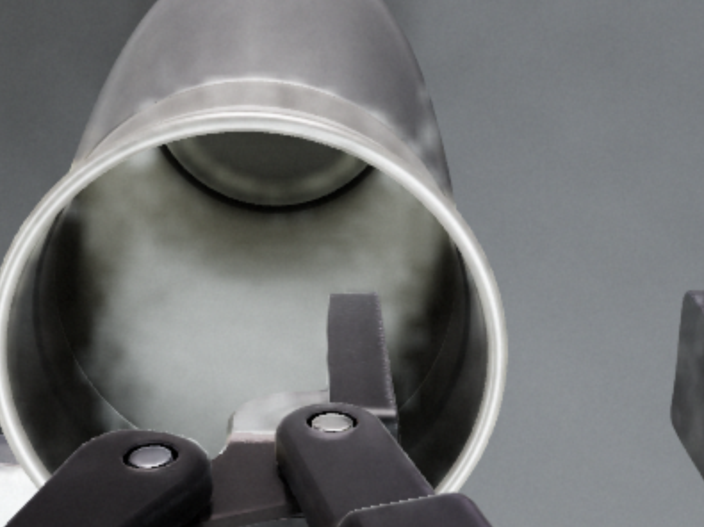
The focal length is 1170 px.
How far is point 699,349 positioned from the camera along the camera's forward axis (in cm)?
15.8

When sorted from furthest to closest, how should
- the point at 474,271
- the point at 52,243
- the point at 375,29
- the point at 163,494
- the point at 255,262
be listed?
the point at 255,262
the point at 375,29
the point at 52,243
the point at 474,271
the point at 163,494

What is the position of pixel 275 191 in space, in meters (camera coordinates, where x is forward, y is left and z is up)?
(0.412, 0.027, 0.025)

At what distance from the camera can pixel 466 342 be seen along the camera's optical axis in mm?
207

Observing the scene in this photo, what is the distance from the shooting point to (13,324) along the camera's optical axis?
186 mm

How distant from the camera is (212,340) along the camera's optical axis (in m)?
0.30

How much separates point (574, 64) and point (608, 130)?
0.03 metres

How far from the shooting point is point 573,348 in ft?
1.45

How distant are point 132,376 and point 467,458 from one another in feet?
0.29

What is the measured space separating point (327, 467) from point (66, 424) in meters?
0.10

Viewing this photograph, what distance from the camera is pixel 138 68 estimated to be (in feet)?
0.80

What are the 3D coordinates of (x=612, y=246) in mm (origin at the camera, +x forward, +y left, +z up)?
(427, -94, 6)

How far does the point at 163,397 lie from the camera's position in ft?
0.83

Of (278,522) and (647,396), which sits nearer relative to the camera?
(278,522)

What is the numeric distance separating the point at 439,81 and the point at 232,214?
0.08 m

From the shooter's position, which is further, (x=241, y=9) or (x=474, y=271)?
(x=241, y=9)

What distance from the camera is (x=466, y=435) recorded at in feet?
0.64

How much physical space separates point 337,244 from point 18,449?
0.634ft

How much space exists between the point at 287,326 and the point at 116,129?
11.9cm

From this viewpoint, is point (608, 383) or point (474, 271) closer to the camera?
point (474, 271)

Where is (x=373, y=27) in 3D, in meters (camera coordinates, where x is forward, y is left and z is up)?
(0.284, -0.005, 0.057)

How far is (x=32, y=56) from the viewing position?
394 mm

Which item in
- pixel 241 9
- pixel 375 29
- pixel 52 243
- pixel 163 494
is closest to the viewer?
pixel 163 494
